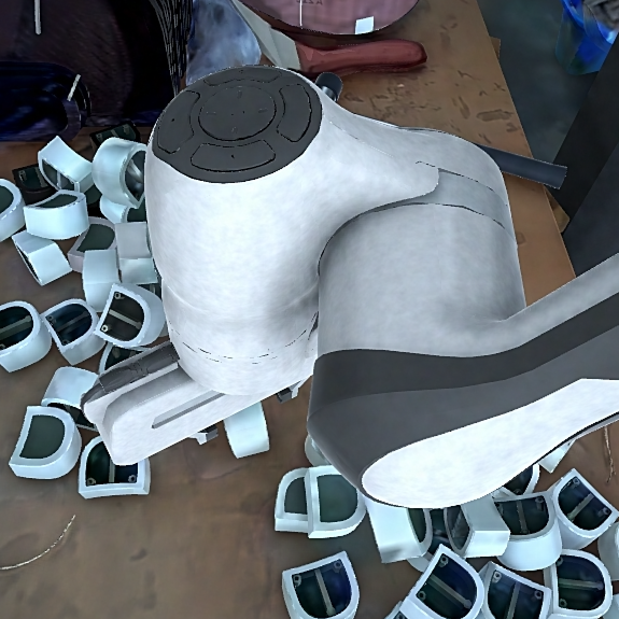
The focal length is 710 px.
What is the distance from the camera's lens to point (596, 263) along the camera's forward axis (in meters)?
1.413

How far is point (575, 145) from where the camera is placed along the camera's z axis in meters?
1.267

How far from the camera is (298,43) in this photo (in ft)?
2.685

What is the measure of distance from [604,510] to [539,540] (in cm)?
7.6

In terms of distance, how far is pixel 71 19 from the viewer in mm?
638

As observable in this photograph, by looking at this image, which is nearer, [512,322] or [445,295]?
[512,322]

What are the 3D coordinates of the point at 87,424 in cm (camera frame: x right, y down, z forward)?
(-17.3, 9.0, 55.2)

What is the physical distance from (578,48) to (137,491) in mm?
1818

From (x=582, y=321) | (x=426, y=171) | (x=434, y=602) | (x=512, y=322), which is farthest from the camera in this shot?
(x=434, y=602)

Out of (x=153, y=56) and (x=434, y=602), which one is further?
(x=153, y=56)

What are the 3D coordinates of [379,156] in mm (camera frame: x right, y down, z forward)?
(30, -65, 300)

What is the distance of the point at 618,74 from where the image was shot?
44.05 inches

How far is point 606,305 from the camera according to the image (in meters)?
0.229

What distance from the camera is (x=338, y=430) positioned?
10.97 inches

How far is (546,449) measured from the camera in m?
0.276

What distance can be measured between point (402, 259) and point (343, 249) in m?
0.033

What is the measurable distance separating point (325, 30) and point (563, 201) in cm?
67.8

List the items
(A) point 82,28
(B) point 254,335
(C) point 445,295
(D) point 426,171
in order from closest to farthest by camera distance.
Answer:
(C) point 445,295
(D) point 426,171
(B) point 254,335
(A) point 82,28

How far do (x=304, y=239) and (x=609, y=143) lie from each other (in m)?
1.005

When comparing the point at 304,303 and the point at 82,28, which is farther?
the point at 82,28

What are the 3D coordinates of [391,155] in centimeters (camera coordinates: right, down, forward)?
(3.5, -6.7, 30.5)

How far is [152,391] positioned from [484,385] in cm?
22.3

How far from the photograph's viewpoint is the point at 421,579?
46.0 centimetres
